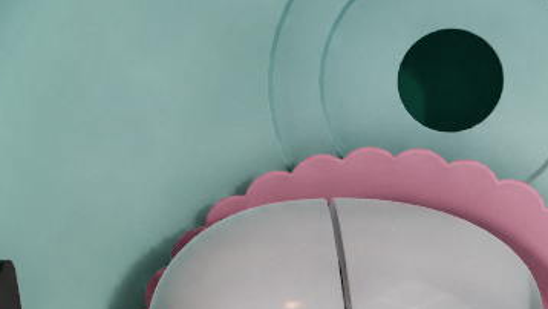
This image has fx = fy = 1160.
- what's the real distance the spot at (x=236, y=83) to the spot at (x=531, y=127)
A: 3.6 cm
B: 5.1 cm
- B: 5.1 cm
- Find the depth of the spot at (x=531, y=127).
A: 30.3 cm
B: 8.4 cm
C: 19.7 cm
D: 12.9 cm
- C: 19.7 cm
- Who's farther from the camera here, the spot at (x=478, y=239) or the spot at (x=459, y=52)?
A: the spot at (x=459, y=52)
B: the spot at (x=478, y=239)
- A: the spot at (x=459, y=52)
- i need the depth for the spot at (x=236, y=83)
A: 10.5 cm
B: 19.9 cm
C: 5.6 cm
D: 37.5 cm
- B: 19.9 cm
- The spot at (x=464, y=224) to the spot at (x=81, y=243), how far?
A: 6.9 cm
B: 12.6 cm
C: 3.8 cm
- A: 6.9 cm
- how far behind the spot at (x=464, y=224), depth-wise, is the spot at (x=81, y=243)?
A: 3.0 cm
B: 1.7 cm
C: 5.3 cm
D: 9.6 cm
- A: 3.0 cm
